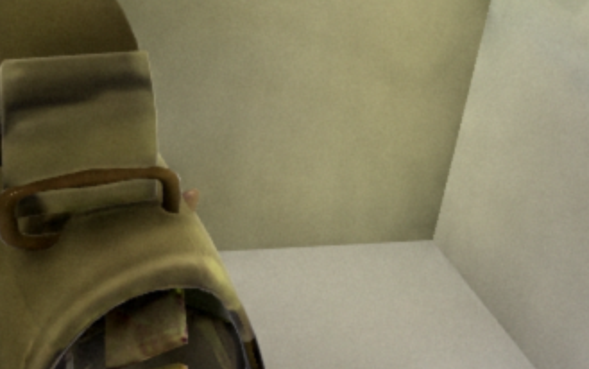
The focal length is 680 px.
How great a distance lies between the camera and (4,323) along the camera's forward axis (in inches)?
4.58

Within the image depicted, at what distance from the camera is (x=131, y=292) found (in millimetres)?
104

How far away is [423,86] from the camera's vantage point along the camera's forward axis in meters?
0.362

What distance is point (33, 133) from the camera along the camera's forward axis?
0.108 metres

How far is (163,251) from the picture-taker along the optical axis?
11.1cm

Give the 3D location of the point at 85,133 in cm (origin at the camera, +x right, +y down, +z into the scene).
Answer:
(-3.6, -0.9, 11.2)

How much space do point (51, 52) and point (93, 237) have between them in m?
0.036

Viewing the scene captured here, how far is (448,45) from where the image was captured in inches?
13.95

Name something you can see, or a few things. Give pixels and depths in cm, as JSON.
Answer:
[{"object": "olive green handbag", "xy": [77, 237], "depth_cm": 11.5}]

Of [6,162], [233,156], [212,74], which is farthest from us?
[233,156]

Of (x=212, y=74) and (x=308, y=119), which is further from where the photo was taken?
(x=308, y=119)

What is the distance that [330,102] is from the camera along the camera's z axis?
351 millimetres

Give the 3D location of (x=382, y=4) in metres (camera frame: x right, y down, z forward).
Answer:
(0.041, -0.086, 0.334)

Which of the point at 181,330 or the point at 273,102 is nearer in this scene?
the point at 181,330

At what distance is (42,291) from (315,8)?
0.244 metres

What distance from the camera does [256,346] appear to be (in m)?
0.126

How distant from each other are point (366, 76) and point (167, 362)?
9.39 inches
